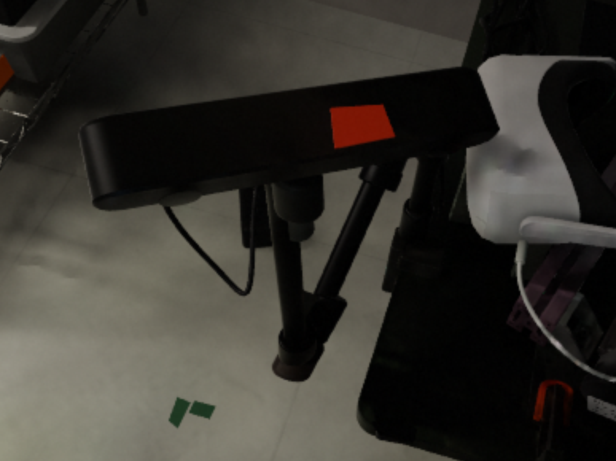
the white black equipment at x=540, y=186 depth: 1.9 feet
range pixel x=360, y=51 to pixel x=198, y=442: 3.5 feet
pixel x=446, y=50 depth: 6.5 feet
